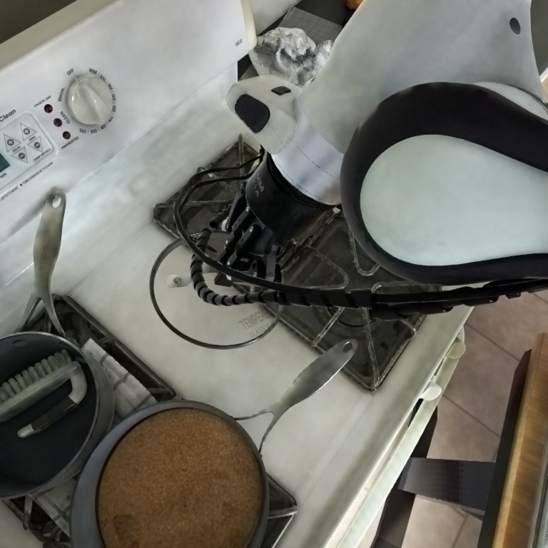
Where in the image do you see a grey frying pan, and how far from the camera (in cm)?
(302, 389), 46.8 cm

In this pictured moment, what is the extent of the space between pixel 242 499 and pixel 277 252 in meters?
0.28

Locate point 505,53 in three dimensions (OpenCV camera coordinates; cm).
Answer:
(13.4, -12.8, 23.8)

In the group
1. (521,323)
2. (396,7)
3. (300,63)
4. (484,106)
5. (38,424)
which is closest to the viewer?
(484,106)

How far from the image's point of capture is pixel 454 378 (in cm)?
153.9

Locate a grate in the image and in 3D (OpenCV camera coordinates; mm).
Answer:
(83, 314), at (-270, 57, 582)

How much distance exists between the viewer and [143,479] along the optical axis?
18.06 inches

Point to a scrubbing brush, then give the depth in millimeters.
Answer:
(53, 375), 480 millimeters

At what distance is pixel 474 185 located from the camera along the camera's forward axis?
0.563 feet

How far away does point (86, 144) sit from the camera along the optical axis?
1.649 ft

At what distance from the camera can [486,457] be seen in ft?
4.72

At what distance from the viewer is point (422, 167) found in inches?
7.01

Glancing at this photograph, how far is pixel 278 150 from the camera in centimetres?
31.9

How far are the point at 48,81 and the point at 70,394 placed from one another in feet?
1.15

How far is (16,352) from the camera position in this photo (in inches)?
19.40

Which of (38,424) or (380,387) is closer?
(38,424)

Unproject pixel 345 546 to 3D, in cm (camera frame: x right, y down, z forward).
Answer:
(10.8, 41.0, 61.8)

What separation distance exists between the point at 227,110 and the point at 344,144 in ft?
1.71

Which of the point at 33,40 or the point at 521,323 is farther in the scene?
the point at 521,323

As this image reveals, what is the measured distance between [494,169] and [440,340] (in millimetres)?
501

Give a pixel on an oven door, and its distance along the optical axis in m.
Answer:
(423, 416), 0.703 m
